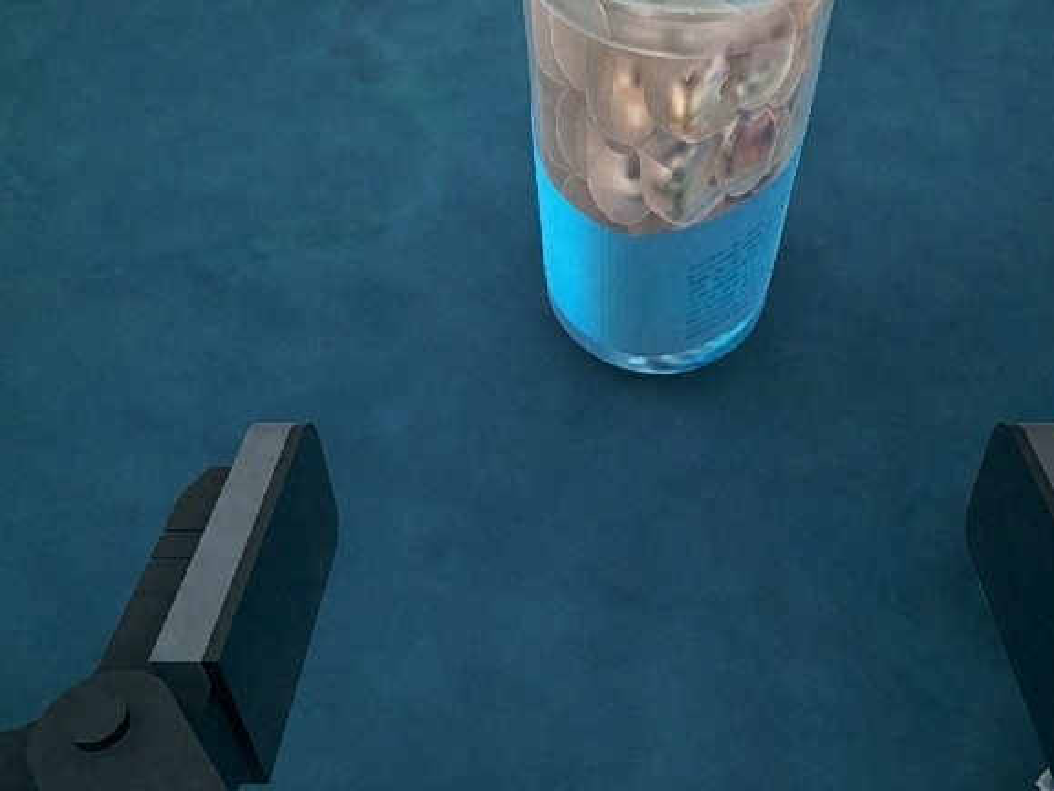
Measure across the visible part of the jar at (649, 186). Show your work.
True span ~ 4.7 cm
Edges: (538, 186), (791, 186)
Span in the image = 791 - 538 = 253 px
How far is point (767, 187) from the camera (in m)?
0.174
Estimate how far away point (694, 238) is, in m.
0.177
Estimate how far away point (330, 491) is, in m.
0.130
